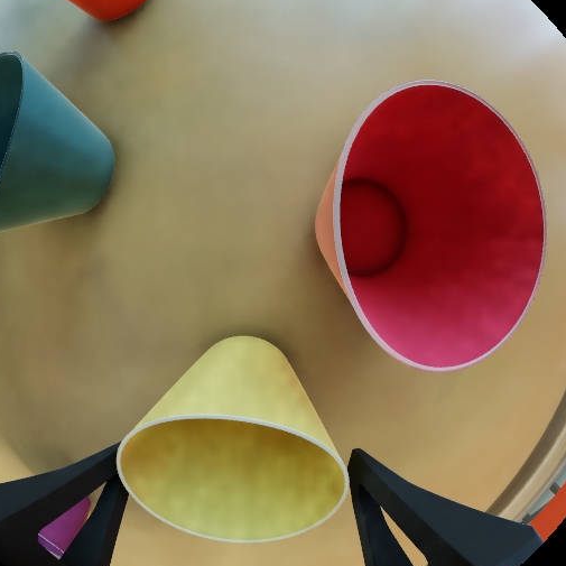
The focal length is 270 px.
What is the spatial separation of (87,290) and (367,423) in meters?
0.205

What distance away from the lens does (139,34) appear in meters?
0.103

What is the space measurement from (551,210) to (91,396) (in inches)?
16.12

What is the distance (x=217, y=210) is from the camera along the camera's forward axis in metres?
0.131

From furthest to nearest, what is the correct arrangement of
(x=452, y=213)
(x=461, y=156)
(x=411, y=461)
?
1. (x=411, y=461)
2. (x=452, y=213)
3. (x=461, y=156)

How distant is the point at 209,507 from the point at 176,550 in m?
0.288

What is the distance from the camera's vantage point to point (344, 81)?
121 mm

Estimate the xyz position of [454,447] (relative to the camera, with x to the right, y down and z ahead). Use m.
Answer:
(0.164, 0.153, 0.181)

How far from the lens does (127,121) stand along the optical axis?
0.117 metres

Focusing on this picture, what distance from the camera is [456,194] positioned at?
0.308 feet

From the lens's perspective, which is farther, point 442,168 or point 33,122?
point 442,168

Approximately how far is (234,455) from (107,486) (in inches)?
2.78

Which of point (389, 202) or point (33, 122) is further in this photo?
point (389, 202)

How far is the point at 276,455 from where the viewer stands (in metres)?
0.118

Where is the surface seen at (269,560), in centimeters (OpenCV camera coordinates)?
(-0.7, 35.7, 20.8)

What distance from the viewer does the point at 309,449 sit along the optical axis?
105 mm

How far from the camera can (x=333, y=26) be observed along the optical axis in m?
0.112
